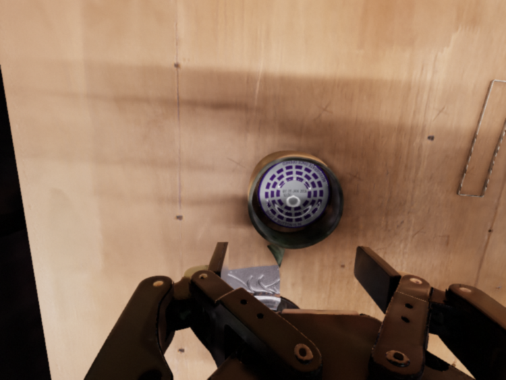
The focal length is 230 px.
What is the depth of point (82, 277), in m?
0.240
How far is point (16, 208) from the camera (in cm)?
52.7
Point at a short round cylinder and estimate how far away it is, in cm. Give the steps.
Location: (326, 224)
Opposite edges: (266, 156), (320, 241)
Apparent size = sqrt((320 - 266)^2 + (241 - 156)^2) = 101 px
Real size: about 8.7 cm
Depth = focal length * real size / apparent size = 230 * 8.7 / 101 = 19.8 cm
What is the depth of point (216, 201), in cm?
22.3
